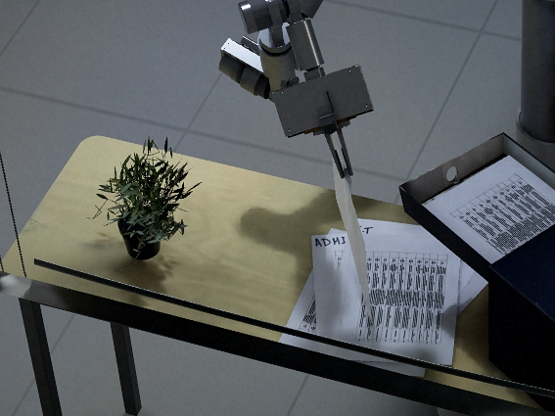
> What depth does the camera see the green plant near (135, 219) at? (Unit: feet) Number only.
14.2
> What's the camera's distance to the point at (53, 157)? (Unit: feet) Number only.
19.0
> Depth of the point at (163, 250) from the viewer? (Unit: feet) Number only.
14.7
> For this image, is the point at (125, 134) less than 30 ft away from the camera?
Yep.
> What distance is the point at (133, 363) from the camera at? (Unit: feet) Number only.
16.7
> What depth does the camera see the point at (258, 240) at? (Unit: feet) Number only.
14.7
> Identify whichever of the point at (417, 334) and the point at (224, 402) lies farther from the camera.
point at (224, 402)
